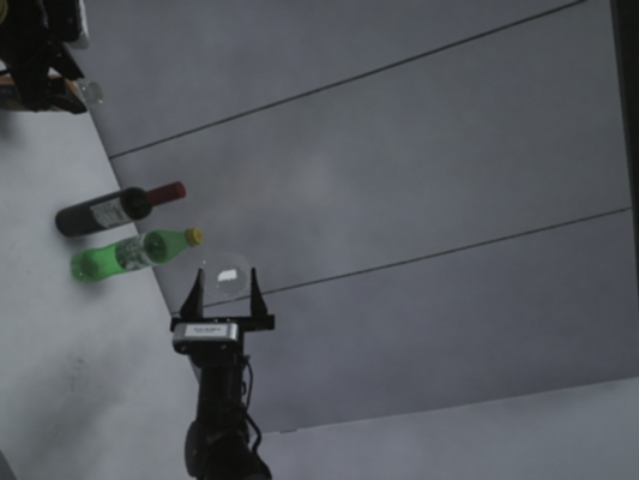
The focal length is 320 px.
Which of the surface at (343, 427) and the green soda bottle near (131, 256) is at the front, depth-wise?
Answer:
green soda bottle near (131, 256)
Which of the surface at (506, 353) and the dark wine bottle near (68, 217) is at the front, depth-wise?
Answer:
dark wine bottle near (68, 217)
Which of the surface at (349, 261) and the transparent cup near (235, 274) is at the front, depth-wise?
Answer:
transparent cup near (235, 274)
Which of the surface at (74, 202) and the surface at (32, 435) is at the front, depth-wise?
Answer:
surface at (32, 435)
Which of the surface at (484, 29) and the surface at (420, 354) is at the front, depth-wise?
Answer:
surface at (484, 29)
How far is it from the surface at (349, 261) over to the surface at (343, 427)? I need it in cm. Leave out the unit.
Answer:
45.4
Determine the distance from the green soda bottle near (131, 256) to the transparent cup near (235, 274). I need it in cm. Leave out the unit.
Answer:
18.4
